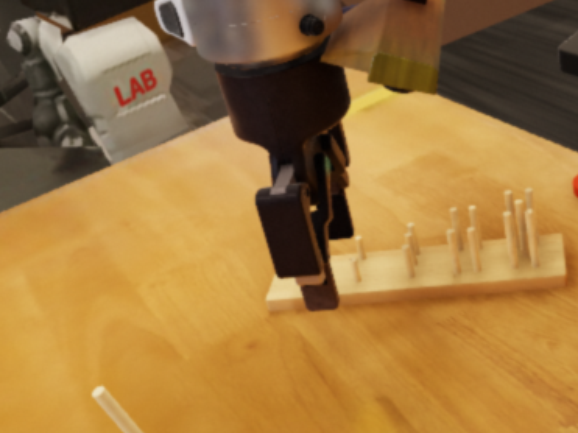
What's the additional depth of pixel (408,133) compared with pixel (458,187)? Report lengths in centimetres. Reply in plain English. Subtracting the depth of pixel (458,187) from that of pixel (408,133) gives 11.5 cm.
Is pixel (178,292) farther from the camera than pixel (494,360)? yes
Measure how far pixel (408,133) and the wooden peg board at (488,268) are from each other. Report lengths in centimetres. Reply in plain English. The distance separating pixel (408,133) and the wooden peg board at (488,268) is roughly 27.2 cm.
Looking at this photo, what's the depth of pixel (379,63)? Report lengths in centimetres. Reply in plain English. Pixel (379,63) appears at a camera distance of 45.9 cm.
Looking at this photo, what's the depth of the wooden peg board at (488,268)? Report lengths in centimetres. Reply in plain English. The distance from the camera to the wooden peg board at (488,268) is 62.2 cm.
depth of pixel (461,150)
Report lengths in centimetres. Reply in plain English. Pixel (461,150) appears at a camera distance of 80.8 cm.
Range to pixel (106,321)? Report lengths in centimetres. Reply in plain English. The estimated depth of pixel (106,321) from the camera is 70.8 cm.
